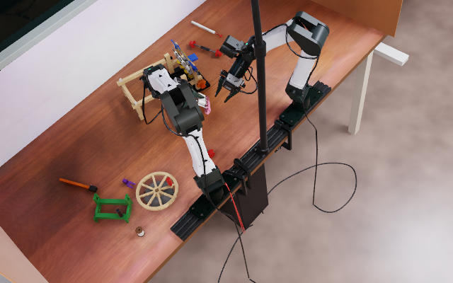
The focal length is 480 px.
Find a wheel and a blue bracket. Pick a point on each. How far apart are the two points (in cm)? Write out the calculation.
Wheel: at (156, 192), depth ≈ 169.5 cm
Blue bracket: at (192, 57), depth ≈ 193.6 cm
Difference across the image ≈ 52.9 cm
Depth difference = 193.6 - 169.5 = 24.1 cm
Straight-line distance = √(difference across the image² + depth difference²) = √(52.9² + 24.1²) = 58.1 cm
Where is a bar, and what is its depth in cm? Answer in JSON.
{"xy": [95, 189], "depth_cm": 176.7}
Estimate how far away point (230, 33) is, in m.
2.17
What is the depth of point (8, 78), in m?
1.72
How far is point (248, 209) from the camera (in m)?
2.29
